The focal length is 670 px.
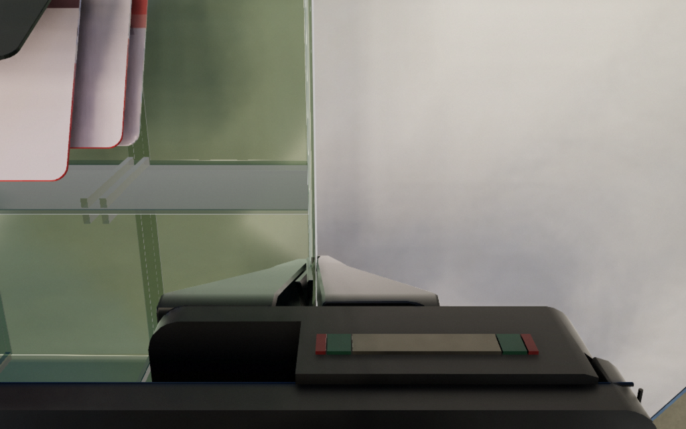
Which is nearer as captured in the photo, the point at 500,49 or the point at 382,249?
the point at 500,49

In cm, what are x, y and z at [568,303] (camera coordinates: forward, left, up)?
(22.4, -7.5, -3.0)

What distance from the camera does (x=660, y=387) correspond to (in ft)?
0.78

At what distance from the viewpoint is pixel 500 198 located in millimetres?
211

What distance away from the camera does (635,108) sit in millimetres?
200

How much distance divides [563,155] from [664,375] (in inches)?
3.58

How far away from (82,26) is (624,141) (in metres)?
0.15

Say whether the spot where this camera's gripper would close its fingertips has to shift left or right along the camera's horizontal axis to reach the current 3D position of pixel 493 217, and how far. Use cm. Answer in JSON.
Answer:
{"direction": "right", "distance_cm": 5.5}

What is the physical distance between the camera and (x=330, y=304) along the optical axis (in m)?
0.12

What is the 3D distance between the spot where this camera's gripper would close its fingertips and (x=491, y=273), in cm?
6.2

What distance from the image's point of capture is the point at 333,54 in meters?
0.20

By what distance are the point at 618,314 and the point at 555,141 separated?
0.216 feet

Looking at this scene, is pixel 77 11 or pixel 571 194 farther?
pixel 571 194

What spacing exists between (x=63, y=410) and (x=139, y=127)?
0.08 meters

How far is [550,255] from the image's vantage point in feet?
0.71

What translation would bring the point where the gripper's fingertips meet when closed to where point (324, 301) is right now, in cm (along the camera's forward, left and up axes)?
(-7.8, -0.4, 0.5)

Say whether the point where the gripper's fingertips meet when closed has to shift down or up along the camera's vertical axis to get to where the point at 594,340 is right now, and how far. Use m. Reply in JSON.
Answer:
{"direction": "down", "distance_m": 0.023}

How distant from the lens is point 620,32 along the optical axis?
0.19 m

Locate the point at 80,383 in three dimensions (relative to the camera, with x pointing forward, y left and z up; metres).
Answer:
(0.096, 0.037, -0.024)

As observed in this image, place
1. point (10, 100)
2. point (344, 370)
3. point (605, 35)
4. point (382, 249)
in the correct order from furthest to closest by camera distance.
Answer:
point (382, 249) > point (605, 35) > point (10, 100) > point (344, 370)

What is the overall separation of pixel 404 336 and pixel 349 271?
0.05m

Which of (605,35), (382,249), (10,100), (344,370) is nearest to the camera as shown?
(344,370)

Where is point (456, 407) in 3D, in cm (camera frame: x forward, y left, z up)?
(9.0, -1.5, -2.6)

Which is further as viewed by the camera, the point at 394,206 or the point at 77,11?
the point at 394,206

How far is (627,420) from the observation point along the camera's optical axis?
0.297ft

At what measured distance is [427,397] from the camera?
0.303ft
